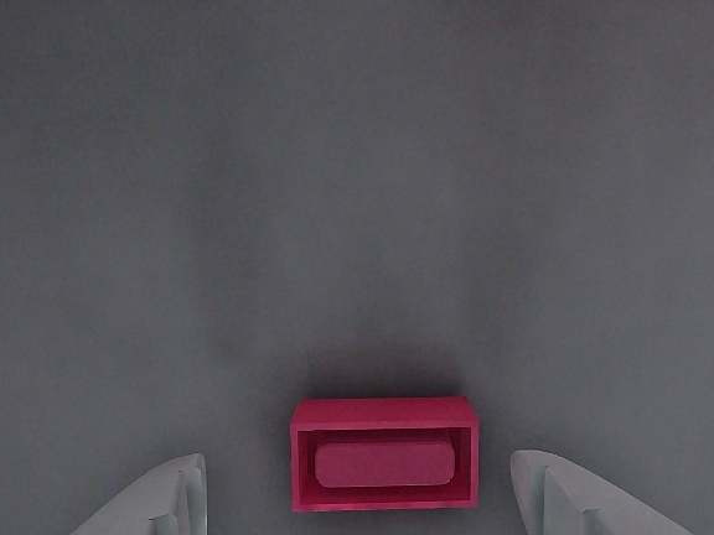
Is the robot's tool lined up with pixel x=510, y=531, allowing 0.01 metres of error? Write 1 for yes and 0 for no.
0
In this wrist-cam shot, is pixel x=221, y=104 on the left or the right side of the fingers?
Left.
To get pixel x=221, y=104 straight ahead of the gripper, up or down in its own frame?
Up.
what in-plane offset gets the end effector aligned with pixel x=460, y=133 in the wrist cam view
0.010 metres to the right and 0.055 metres up.
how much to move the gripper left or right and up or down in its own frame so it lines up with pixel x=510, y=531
0.021 metres to the right and 0.025 metres down.
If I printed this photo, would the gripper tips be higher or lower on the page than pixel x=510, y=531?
Higher.
